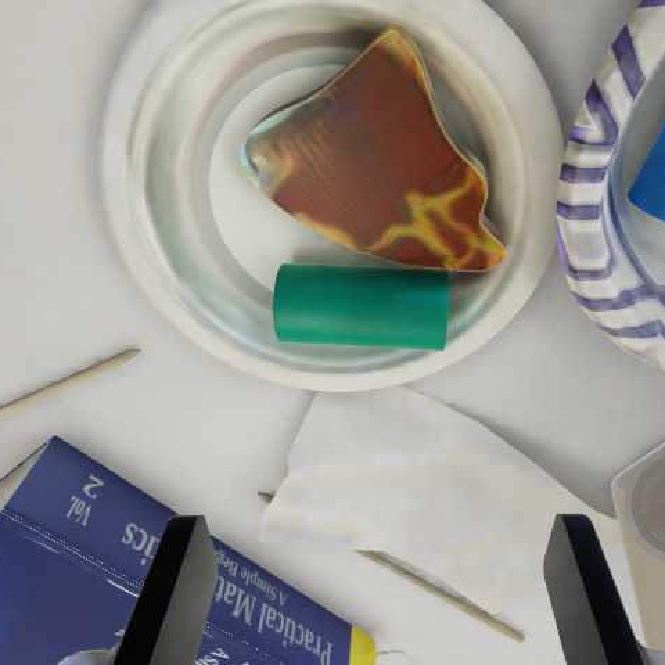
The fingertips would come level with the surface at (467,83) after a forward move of ninety-six millimetres.
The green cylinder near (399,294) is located seventy-eight millimetres from the end effector's fingertips.
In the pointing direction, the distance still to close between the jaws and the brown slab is eighty-six millimetres.
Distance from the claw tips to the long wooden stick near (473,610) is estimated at two hundred fifty-six millimetres.
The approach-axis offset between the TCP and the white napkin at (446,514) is ninety-nine millimetres.
